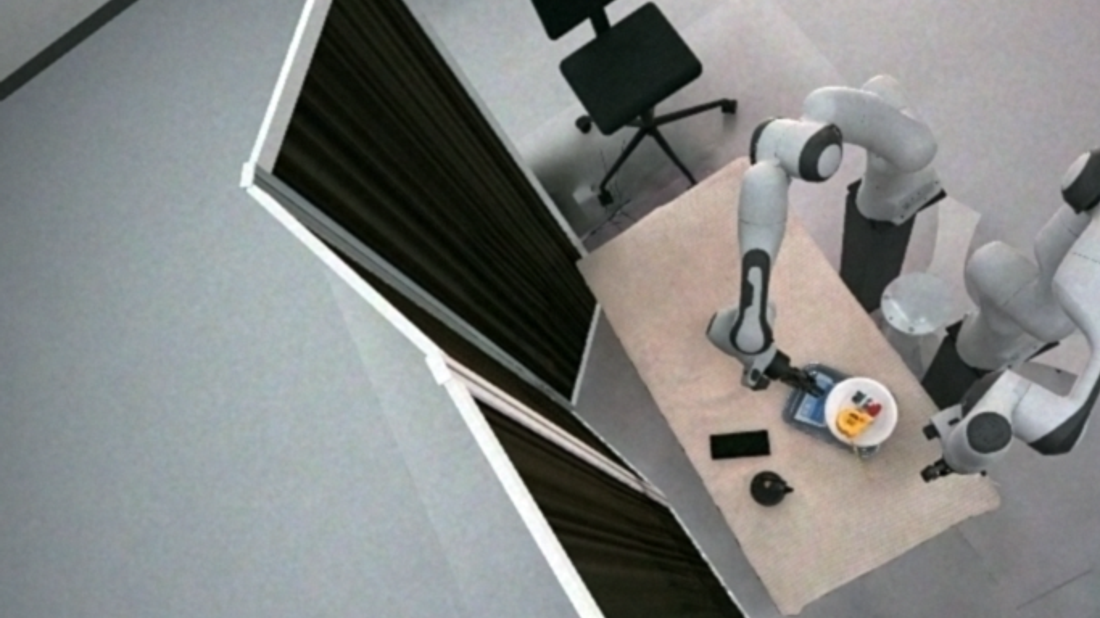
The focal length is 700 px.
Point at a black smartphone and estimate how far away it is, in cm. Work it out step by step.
Pixel: (723, 444)
Edge pixels: (710, 447), (769, 442)
Size in the image = sqrt((769 - 710)^2 + (447 - 442)^2) = 59 px
True size ≈ 16.0 cm
Distance = focal length * true size / size in the image = 700 * 16.0 / 59 = 189.8 cm
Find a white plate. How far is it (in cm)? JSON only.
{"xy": [843, 401], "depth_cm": 181.4}
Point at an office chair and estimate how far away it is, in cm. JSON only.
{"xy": [624, 65], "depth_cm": 261.4}
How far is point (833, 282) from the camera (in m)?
1.955
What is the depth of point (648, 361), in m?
2.041
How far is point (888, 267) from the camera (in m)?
2.262
